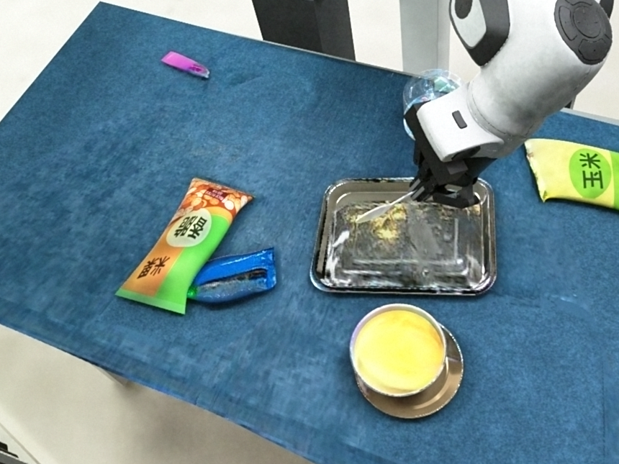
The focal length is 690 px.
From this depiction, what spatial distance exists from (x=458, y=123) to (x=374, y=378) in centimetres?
33.8

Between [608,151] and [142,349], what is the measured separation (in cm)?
73.8

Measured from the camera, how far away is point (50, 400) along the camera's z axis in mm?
1752

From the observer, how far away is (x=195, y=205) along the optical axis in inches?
41.39

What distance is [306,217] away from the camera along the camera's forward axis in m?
1.05

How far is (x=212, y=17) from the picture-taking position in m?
2.37

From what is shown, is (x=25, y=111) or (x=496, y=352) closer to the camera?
(x=496, y=352)

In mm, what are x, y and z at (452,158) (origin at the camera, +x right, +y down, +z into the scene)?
(150, -77, 716)

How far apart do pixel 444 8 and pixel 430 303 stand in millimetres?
662

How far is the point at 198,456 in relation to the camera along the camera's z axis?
63.90 inches

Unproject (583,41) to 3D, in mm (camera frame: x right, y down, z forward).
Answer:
(246, -171, 606)

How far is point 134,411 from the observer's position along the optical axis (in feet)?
5.59

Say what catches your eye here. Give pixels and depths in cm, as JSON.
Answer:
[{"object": "yellow green snack bag", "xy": [560, 171], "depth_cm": 99.0}, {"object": "blue snack bag", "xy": [243, 276], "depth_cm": 98.2}]

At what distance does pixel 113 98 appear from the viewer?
1.24 m

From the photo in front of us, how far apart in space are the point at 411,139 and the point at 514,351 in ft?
1.25

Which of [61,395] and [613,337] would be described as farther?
[61,395]

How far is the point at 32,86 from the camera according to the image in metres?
1.28

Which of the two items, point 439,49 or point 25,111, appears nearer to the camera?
point 25,111
